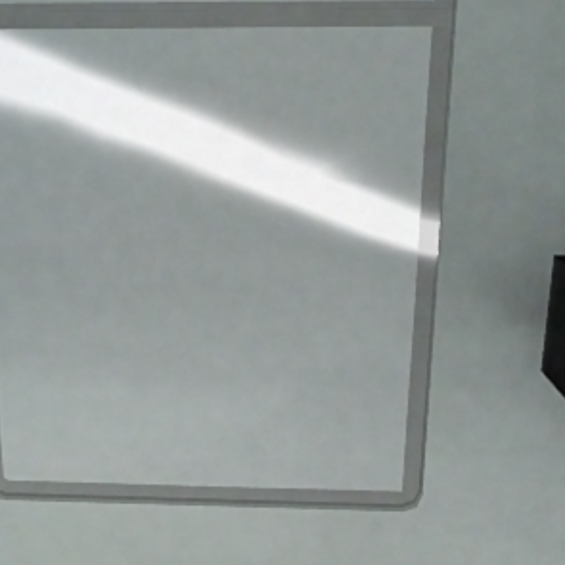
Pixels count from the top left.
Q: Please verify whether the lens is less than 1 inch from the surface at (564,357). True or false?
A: False
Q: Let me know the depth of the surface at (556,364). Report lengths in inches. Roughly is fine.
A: Roughly 3 inches
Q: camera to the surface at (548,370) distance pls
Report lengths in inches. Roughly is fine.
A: Roughly 3 inches
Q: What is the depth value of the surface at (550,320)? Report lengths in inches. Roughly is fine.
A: Roughly 3 inches
